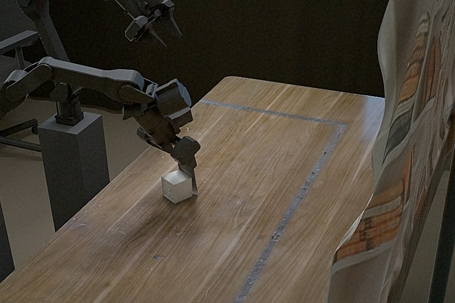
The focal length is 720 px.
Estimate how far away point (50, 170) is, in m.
2.208
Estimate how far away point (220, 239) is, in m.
1.609
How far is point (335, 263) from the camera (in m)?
0.941
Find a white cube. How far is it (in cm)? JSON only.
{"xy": [174, 182], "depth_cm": 172.7}
